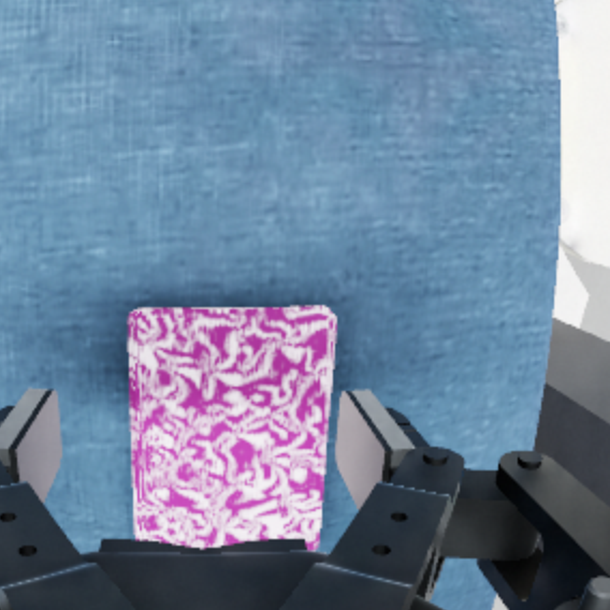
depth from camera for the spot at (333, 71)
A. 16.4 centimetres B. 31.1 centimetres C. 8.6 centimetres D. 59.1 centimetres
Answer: A
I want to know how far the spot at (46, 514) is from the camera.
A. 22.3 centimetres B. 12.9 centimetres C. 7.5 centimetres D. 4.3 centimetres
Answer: C
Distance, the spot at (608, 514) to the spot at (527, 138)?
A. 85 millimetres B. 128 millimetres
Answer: B
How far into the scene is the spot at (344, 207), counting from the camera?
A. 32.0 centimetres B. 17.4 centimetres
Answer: B
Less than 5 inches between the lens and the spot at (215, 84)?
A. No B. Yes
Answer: A
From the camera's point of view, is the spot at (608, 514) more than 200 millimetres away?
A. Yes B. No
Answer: B
